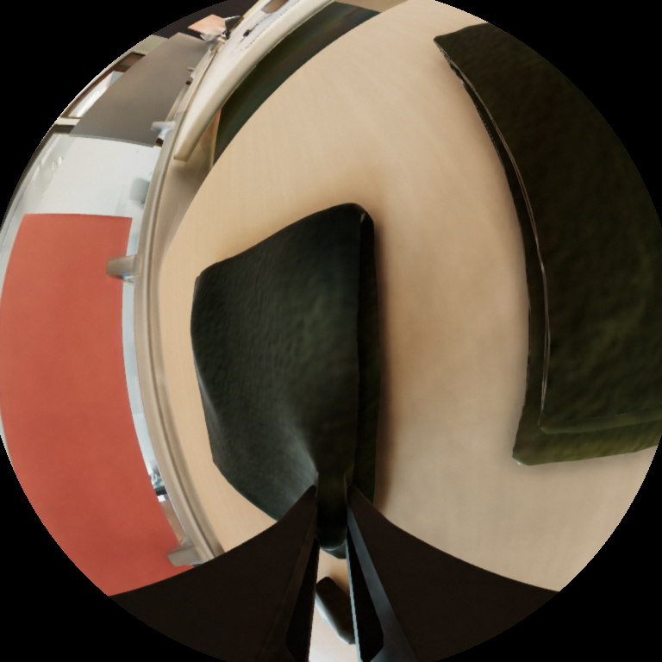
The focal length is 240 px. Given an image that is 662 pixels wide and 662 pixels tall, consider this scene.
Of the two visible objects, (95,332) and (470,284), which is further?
(95,332)

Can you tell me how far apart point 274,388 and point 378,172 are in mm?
99

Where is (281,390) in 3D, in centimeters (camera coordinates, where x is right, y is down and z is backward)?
(-2.0, 2.4, -9.3)

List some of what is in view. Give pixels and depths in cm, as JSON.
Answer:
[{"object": "folded dark green towel", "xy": [307, 384], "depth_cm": 7.9}]

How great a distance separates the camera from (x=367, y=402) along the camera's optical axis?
0.075 metres

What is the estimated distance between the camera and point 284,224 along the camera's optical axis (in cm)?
11.6

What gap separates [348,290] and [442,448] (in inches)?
2.41

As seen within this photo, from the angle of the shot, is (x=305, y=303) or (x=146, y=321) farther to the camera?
(x=146, y=321)

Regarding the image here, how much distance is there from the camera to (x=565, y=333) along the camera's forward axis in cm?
3.6

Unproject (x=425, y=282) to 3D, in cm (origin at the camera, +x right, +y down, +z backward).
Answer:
(3.0, -1.6, -7.1)

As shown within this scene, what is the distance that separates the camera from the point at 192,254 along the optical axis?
220 mm

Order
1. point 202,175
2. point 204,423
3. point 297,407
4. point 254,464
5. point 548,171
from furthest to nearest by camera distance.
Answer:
point 202,175
point 204,423
point 254,464
point 297,407
point 548,171

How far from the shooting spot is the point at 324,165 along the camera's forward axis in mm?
97

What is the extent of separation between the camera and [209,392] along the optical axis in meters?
0.138

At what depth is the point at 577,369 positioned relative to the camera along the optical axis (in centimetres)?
3.3

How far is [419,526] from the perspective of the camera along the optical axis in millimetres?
71

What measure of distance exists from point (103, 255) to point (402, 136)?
0.560m

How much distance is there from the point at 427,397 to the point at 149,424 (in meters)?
0.455
